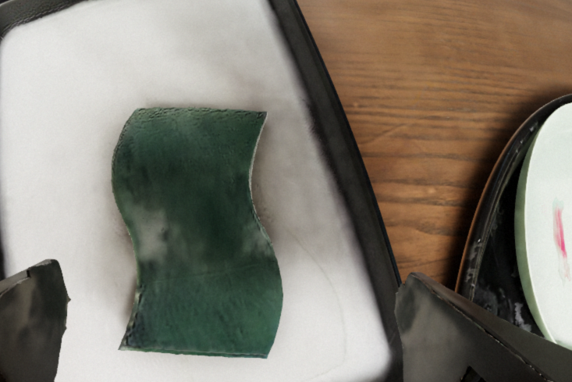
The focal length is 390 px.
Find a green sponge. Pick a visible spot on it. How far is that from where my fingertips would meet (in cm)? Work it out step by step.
Where the fingertips would meet: at (234, 290), depth ≈ 9.7 cm
Green sponge: at (168, 214), depth ≈ 16.7 cm
Forward = object depth − fingertip depth = 16.7 − 9.7 = 7.0 cm
Right of the fingertips ≈ -2.9 cm
Down from the fingertips ≈ -1.3 cm
Total distance = √(forward² + right² + down²) = √(7.0² + (-2.9)² + (-1.3)²) = 7.7 cm
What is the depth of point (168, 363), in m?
0.164
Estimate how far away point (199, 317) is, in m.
0.156
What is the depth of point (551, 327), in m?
0.181
